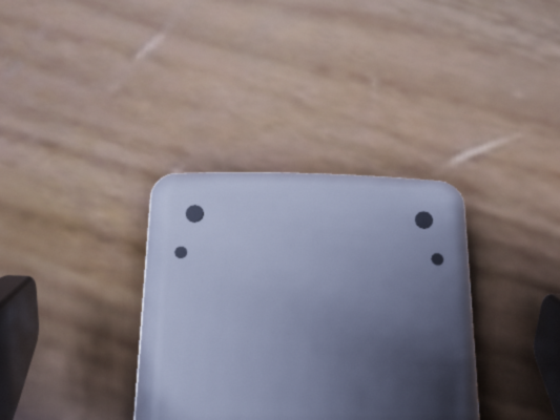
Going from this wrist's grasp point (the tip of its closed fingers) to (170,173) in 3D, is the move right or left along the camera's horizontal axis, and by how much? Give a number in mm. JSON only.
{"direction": "left", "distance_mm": 22}

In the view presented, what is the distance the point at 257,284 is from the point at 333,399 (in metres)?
0.023

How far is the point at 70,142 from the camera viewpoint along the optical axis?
139 mm

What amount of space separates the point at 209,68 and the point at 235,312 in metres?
0.052

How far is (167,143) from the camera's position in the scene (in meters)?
0.140

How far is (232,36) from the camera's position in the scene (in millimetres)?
148

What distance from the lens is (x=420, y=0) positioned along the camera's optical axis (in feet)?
0.502

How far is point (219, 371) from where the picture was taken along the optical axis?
118 millimetres

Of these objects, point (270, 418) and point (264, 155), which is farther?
point (264, 155)

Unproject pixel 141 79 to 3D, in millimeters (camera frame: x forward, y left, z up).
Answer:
(144, 27, 26)

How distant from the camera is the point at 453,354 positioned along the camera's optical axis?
12.1cm

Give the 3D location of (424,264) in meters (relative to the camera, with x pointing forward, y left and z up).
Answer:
(0.126, -0.025, -0.009)

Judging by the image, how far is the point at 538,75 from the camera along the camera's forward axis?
0.149 meters

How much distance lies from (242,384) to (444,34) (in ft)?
0.270

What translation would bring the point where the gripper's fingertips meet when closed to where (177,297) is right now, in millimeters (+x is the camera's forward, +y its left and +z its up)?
(10, 19, 2)

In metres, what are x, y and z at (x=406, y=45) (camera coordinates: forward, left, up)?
(0.149, -0.026, 0.033)

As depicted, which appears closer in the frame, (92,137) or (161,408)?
(161,408)

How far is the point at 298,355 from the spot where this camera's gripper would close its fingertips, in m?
0.011

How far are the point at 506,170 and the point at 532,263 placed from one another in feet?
0.061

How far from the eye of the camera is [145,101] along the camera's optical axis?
143 millimetres

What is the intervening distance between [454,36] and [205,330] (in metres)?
0.079

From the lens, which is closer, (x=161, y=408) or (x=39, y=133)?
(x=161, y=408)

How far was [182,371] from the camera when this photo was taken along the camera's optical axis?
118mm

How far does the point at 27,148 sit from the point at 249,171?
0.139 feet
